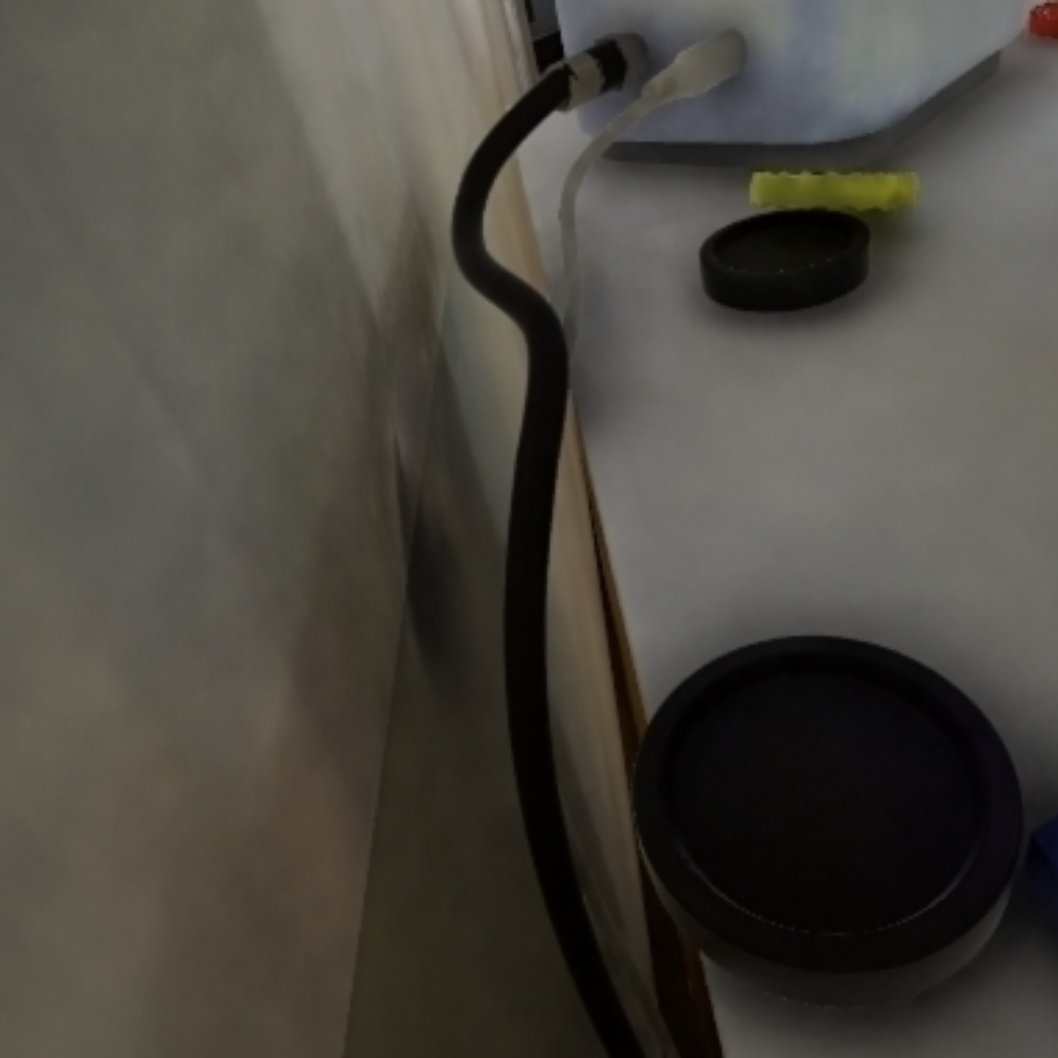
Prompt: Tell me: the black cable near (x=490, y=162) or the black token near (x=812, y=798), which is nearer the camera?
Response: the black token

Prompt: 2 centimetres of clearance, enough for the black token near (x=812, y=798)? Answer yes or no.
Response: no

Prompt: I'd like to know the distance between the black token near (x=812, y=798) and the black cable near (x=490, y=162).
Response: approximately 15.7 centimetres

